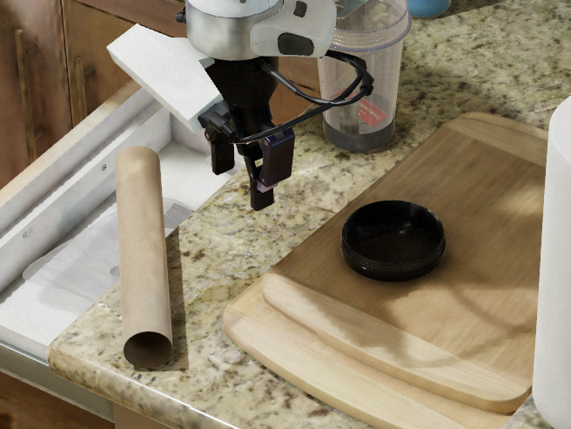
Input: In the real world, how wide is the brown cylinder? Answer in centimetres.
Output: 5
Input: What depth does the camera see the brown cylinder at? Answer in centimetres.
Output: 236
